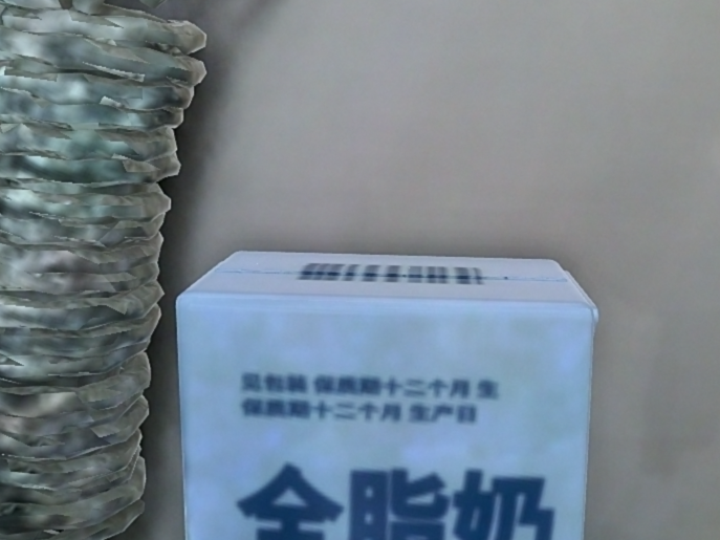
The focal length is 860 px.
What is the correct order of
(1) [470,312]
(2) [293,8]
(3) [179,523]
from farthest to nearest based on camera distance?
(3) [179,523], (2) [293,8], (1) [470,312]

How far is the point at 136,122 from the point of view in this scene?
0.454 feet

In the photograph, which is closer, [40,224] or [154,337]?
[40,224]

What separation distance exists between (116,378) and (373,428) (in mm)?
49

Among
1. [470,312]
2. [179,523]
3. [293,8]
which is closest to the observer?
[470,312]

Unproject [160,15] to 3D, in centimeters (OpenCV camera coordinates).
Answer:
(-3.7, -4.7, 16.1)

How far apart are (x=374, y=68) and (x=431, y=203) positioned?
27 mm

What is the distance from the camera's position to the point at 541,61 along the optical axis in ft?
0.52

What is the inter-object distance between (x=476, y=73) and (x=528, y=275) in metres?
0.04

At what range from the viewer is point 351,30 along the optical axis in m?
0.16

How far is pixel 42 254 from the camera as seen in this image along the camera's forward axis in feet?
0.46

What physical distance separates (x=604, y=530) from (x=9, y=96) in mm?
137

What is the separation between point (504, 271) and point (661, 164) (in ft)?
0.13

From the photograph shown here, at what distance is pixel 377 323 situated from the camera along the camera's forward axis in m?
0.13

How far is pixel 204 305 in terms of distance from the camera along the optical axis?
13.1 centimetres

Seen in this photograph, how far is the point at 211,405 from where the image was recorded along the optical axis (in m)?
0.13

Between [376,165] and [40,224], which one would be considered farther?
[376,165]

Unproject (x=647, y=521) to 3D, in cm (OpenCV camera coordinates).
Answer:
(5.9, 5.2, 17.3)

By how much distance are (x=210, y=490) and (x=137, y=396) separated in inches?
1.19

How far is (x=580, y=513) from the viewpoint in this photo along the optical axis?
0.13 meters

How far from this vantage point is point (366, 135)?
0.532 ft

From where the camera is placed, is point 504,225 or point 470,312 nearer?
point 470,312

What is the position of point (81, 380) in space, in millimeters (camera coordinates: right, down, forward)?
(-47, 19, 150)
